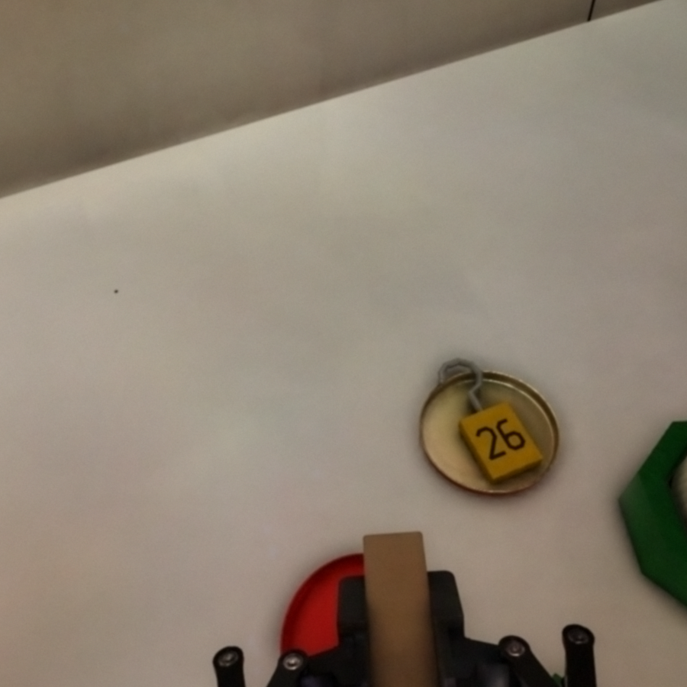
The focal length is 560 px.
Prompt: Identify the one closer to the camera: the spot at (98, 368) or the spot at (390, 453).
Response: the spot at (390, 453)

Prompt: From the camera, how far is the yellow tag at (499, 443) (centimetres)?
Response: 25.7 centimeters

Prompt: For this image, determine the depth of the spot at (225, 622). I need it in centimetres.
Response: 22.8 centimeters

Prompt: Give me the range from the camera to the spot at (442, 661). I need it in centimetres.
Response: 13.6 centimeters

Prompt: Compare the depth of the spot at (516, 444) and the spot at (559, 243); which is closer to the camera?
Response: the spot at (516, 444)

Prompt: what is distance of the spot at (49, 416) to the camera
I need it in centimetres.
Response: 29.8 centimeters

Prompt: Find the distance between the spot at (225, 622) and the yellow tag at (499, 443). I need it in centimetres.
Response: 13.9 centimeters

